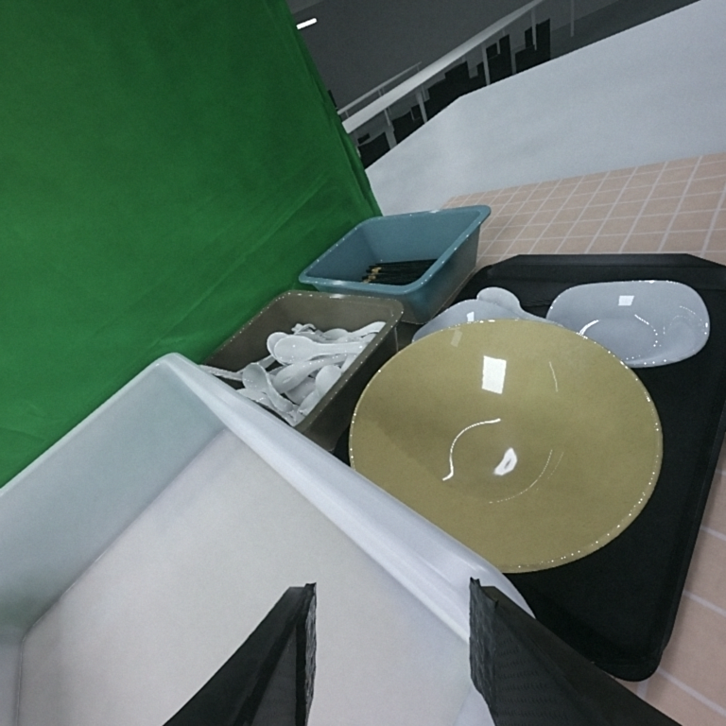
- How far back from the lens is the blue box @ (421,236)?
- 58.4 centimeters
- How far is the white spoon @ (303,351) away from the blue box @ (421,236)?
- 32.3 centimeters
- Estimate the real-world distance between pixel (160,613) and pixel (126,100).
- 60.1 centimeters
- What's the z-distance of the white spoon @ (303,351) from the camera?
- 45.4 centimeters
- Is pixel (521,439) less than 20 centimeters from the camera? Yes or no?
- No
